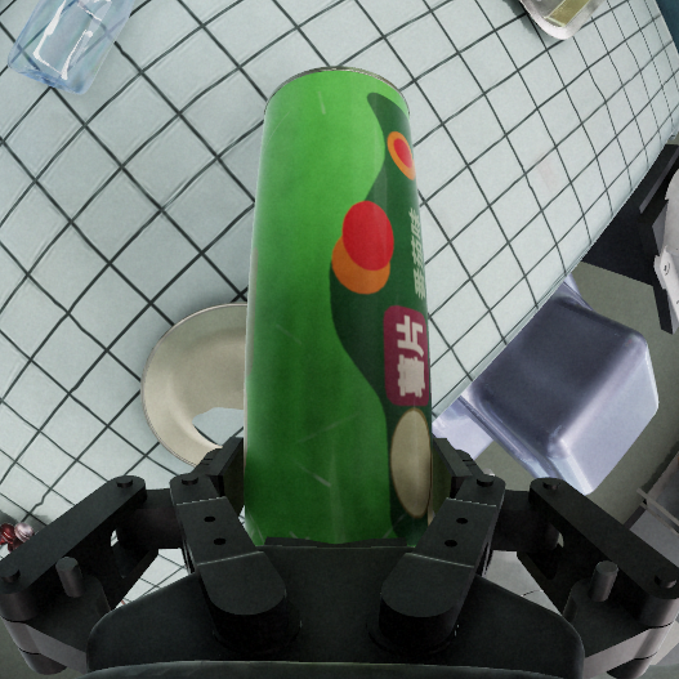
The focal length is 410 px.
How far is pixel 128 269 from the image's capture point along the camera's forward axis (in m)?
0.23

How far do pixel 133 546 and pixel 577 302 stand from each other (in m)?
0.62

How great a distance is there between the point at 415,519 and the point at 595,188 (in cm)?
36.5

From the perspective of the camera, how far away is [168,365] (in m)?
0.25

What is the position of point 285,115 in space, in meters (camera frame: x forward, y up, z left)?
(0.137, 0.085, 0.021)

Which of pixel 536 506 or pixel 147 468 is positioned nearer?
pixel 536 506

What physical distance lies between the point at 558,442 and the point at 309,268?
43.0 centimetres

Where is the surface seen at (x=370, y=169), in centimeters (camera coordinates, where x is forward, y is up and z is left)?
(12.7, 5.7, -1.0)

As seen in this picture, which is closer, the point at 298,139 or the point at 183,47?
the point at 298,139

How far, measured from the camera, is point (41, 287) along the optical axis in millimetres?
211

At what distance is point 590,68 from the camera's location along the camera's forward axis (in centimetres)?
27.2

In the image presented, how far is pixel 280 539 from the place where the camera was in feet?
0.27

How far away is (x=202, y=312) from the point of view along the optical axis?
243 mm

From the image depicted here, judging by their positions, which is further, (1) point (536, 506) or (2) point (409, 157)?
(2) point (409, 157)

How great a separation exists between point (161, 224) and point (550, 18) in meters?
0.36

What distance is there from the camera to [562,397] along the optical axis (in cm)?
44.6

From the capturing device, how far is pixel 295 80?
139mm
